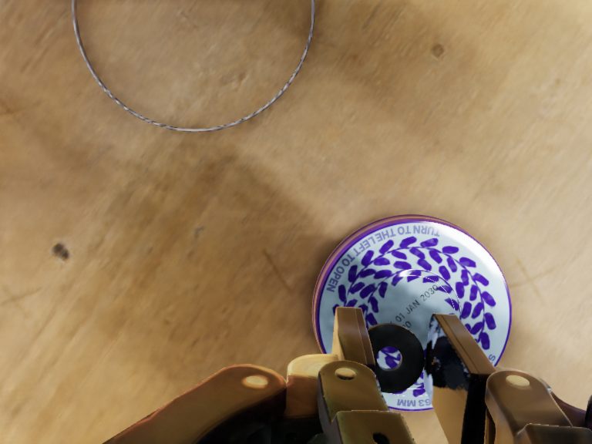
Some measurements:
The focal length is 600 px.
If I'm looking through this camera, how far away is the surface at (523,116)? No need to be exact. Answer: 20 centimetres
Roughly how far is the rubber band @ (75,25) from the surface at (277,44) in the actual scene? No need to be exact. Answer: 7 centimetres
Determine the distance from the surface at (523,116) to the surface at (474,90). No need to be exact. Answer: 2 centimetres
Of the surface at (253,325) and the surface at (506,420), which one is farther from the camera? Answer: the surface at (253,325)
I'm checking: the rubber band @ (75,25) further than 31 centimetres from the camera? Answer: no
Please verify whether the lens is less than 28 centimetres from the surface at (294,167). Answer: yes
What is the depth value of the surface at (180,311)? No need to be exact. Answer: 21 centimetres
